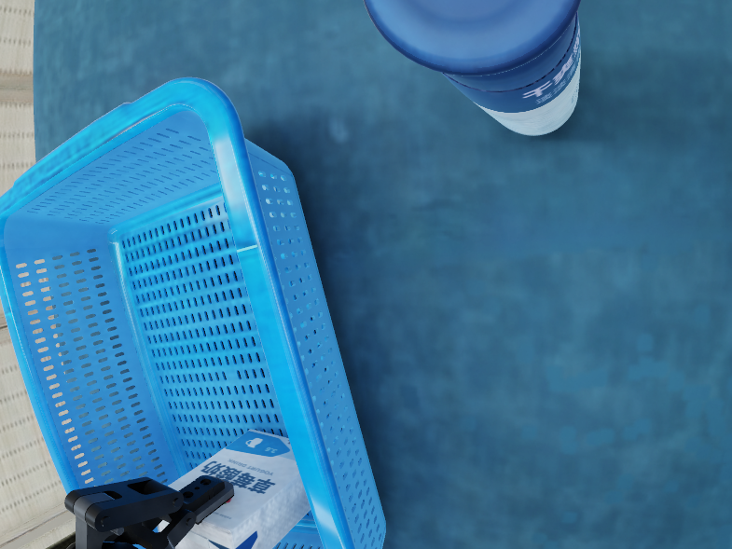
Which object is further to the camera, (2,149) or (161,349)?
(2,149)

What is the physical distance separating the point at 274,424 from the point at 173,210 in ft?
0.58

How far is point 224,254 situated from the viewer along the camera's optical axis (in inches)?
13.40

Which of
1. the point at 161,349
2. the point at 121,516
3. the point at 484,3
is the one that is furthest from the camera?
the point at 161,349

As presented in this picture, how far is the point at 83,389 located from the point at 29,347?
5.7 centimetres

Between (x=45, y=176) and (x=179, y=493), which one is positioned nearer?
(x=179, y=493)

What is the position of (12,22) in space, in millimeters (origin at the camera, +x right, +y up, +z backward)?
(-663, 470, -681)

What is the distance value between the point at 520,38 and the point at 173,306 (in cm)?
34.6

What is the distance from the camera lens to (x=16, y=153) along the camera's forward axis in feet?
2.54

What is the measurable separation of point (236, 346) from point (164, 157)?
149 millimetres

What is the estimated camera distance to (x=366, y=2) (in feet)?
0.32

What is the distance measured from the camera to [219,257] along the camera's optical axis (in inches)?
13.49

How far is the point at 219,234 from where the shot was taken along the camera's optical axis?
33.9 cm

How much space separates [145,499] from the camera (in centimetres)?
20.7

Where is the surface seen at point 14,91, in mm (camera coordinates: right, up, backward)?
(-669, 342, -734)

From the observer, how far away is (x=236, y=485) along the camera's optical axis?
0.28m

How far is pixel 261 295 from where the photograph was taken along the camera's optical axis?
8.10 inches
